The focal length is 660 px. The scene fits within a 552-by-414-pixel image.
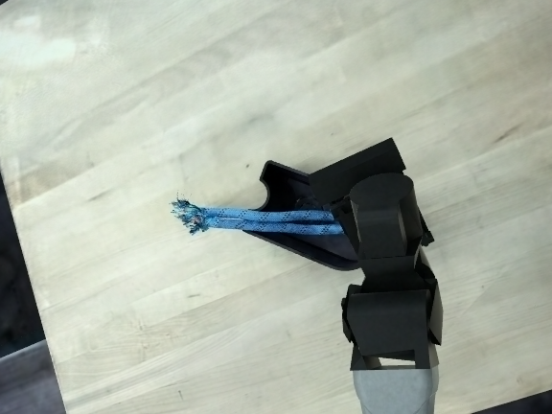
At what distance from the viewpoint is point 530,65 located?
2.583 feet

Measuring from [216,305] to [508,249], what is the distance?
38.5 centimetres

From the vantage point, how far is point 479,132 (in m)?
0.80

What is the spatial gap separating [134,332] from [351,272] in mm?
329

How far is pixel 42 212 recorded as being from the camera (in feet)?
3.35

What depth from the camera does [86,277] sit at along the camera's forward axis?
38.70 inches

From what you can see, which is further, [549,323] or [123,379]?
[123,379]

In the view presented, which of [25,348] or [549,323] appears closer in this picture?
[549,323]

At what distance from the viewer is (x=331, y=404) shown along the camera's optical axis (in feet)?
2.75

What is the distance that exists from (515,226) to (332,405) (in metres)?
0.32

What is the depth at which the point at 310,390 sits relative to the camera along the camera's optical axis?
85.0 centimetres

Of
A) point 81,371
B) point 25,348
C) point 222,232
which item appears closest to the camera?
point 222,232

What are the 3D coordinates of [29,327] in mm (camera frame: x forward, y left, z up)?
(2060, 768, -374)

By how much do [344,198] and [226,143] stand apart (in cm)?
28.0

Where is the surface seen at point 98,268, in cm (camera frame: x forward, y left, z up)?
(97.7, 26.2, -9.1)

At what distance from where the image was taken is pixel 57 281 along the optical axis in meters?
1.00

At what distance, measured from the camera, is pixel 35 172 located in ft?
3.38
